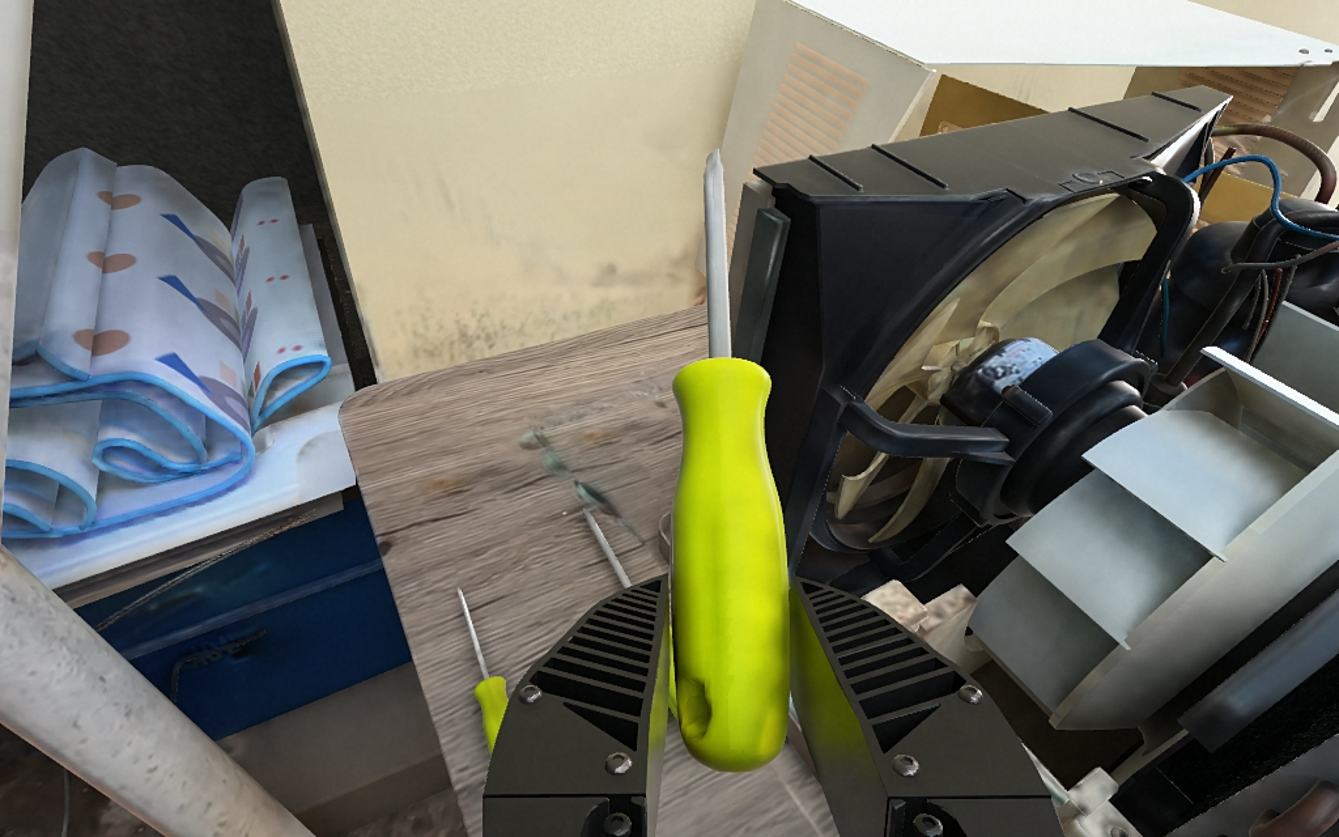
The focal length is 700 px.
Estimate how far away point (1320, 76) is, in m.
0.598
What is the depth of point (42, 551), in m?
0.592
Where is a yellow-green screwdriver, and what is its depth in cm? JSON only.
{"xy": [744, 509], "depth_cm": 15.0}
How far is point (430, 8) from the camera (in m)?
0.500
